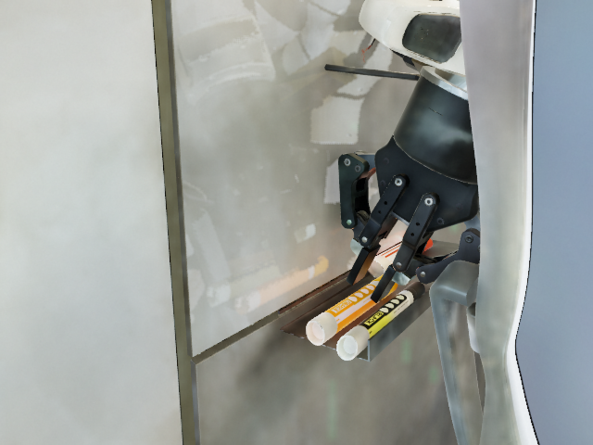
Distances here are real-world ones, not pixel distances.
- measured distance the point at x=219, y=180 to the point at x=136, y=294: 81 millimetres
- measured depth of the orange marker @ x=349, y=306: 334 millimetres
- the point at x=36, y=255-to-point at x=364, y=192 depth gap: 169 millimetres
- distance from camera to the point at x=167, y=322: 249 millimetres
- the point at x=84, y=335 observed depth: 209 millimetres
